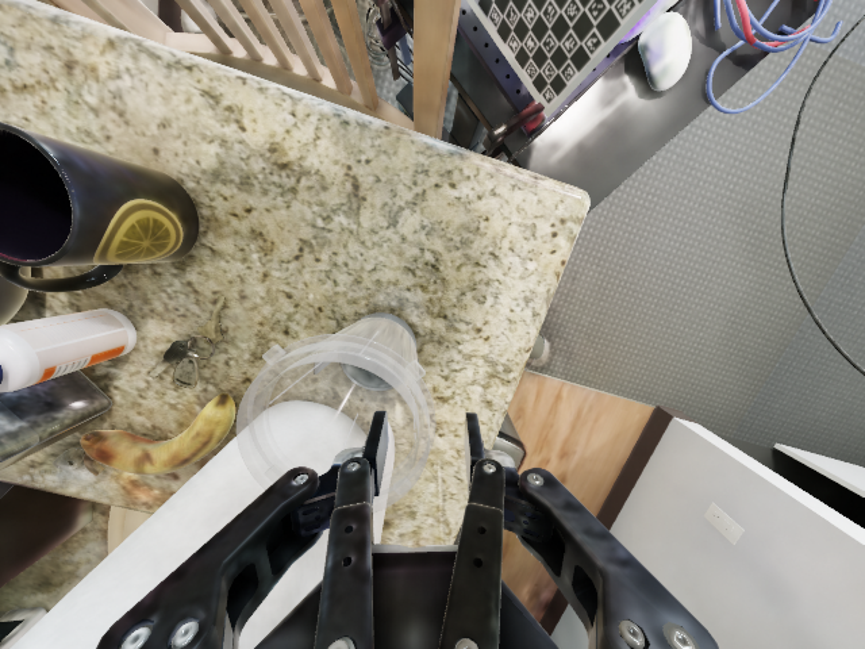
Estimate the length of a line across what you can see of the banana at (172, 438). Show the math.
Physical size ≈ 13.9 cm
Edge pixels: (97, 461), (233, 421)
Size in pixels = √((233 - 97)² + (461 - 421)²) = 142 px
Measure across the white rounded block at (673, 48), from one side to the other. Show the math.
Physical size ≈ 7.5 cm
Edge pixels: (642, 58), (691, 43)
Size in pixels = √((691 - 642)² + (58 - 43)²) = 51 px
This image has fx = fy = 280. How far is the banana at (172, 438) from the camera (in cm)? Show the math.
Depth = focal length × physical size / size in pixels = 280 × 13.9 / 142 = 27.4 cm
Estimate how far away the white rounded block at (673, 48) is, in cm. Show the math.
Depth = focal length × physical size / size in pixels = 280 × 7.5 / 51 = 41.2 cm
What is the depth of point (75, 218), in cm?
17.5
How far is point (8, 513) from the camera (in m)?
0.368
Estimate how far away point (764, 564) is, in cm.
91.0
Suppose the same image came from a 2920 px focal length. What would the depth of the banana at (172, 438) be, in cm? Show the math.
Depth = focal length × physical size / size in pixels = 2920 × 13.9 / 142 = 285.8 cm
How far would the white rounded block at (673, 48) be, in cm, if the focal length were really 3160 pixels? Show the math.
Depth = focal length × physical size / size in pixels = 3160 × 7.5 / 51 = 464.7 cm
